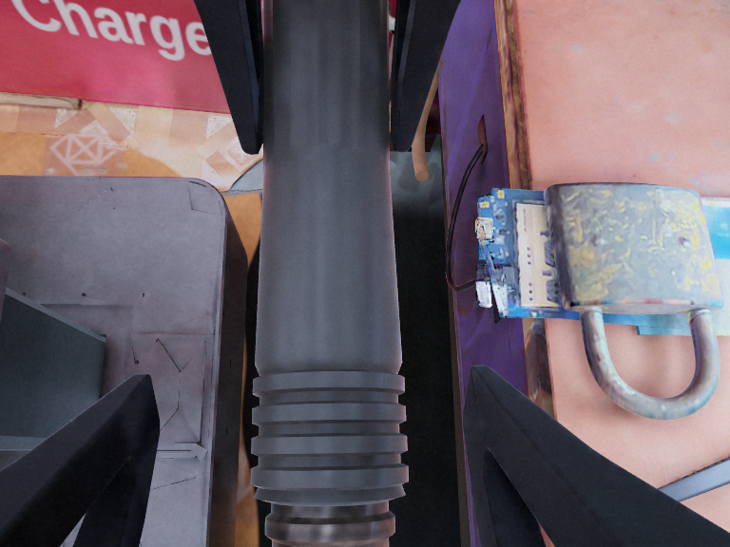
the dark grey tool handle seen at (343,89) vs pixel (547,221) closest ... The dark grey tool handle seen at (343,89).
the weathered padlock seen at (643,246)/pixel (284,483) farther from lens ... The weathered padlock seen at (643,246).
depth at pixel (511,524) ... 9.5 centimeters.
